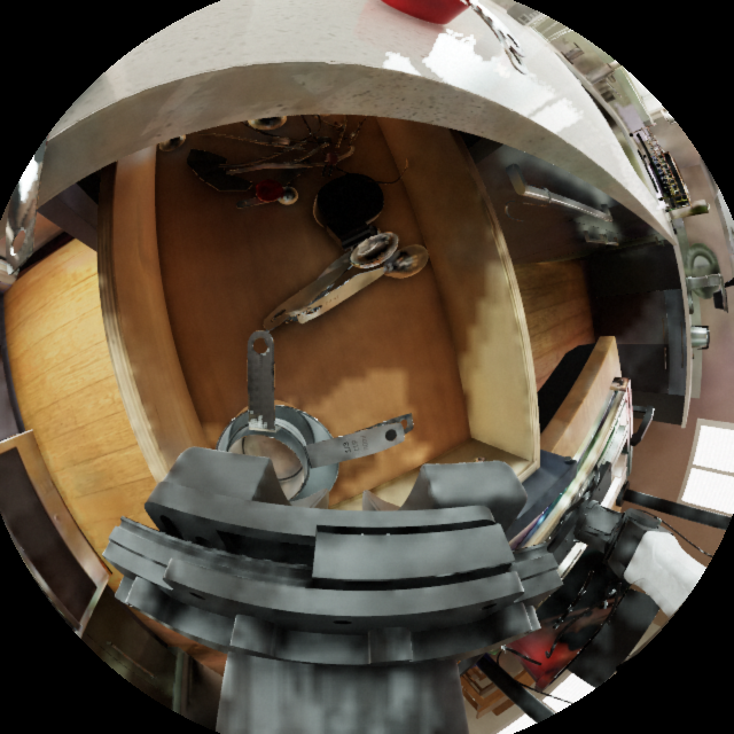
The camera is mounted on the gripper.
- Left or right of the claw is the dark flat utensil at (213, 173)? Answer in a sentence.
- With respect to the fingers, the dark flat utensil at (213, 173) is located on the left.
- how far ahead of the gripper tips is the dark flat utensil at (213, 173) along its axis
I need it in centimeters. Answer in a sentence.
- The dark flat utensil at (213, 173) lies ahead of the gripper tips, along the gripper axis, by 12.8 centimeters.
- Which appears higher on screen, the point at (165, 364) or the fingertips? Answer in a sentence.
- The point at (165, 364) is higher in the image.
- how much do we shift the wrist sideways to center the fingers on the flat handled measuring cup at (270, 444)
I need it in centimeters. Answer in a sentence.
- Measured sideways from the fingers, the position of the flat handled measuring cup at (270, 444) is 5.9 centimeters to the left.
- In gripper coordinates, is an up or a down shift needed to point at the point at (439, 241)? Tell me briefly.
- Shift up.
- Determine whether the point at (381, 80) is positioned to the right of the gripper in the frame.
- yes
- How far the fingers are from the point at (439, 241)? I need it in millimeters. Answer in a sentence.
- The Euclidean distance from the gripper fingertips to the point at (439, 241) is 225 millimeters.
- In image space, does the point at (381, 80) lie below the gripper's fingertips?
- No.
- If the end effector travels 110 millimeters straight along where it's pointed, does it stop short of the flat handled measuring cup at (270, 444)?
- no
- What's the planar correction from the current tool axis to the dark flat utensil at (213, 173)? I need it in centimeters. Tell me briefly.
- Shift 12.1 centimeters to the left and 21.6 centimeters up.
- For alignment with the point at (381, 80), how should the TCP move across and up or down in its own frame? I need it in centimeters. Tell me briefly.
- You'd move 2.0 centimeters to the right and 21.9 centimeters up.
